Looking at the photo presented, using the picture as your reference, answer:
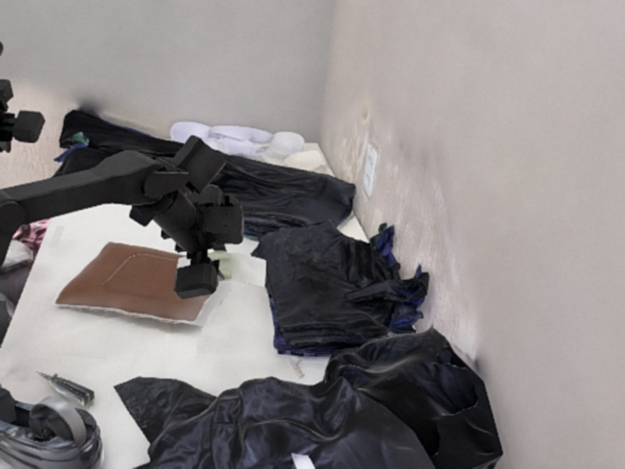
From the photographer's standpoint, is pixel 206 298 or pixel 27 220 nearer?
pixel 27 220

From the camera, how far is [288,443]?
0.779 m

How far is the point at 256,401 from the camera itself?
84.6 centimetres

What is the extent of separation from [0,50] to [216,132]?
82.8 centimetres

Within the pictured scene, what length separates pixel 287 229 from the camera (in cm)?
140.7

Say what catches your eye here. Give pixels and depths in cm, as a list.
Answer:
- white paper slip [245, 269]: 106.6 cm
- black thread snips [83, 393]: 97.9 cm
- lilac white bra cup [223, 131]: 194.8 cm
- dark folded garments [332, 335]: 111.3 cm
- tape roll [62, 424]: 83.6 cm

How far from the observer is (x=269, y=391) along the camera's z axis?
0.856m

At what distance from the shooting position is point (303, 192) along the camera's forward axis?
1.617 metres

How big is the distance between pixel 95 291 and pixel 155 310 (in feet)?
0.435

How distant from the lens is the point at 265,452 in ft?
2.571

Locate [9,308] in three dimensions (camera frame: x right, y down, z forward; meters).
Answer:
(-0.858, 0.209, 1.812)

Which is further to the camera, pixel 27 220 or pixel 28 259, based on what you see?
pixel 28 259

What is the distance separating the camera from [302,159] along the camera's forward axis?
1869 millimetres

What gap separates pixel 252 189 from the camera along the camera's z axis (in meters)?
1.624

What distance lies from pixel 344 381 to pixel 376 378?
0.314 ft

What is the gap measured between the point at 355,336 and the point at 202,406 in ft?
0.974

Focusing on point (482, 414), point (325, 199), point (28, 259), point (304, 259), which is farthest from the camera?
point (28, 259)

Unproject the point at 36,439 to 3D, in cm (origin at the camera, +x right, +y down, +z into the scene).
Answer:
(-36.9, 27.3, 85.6)
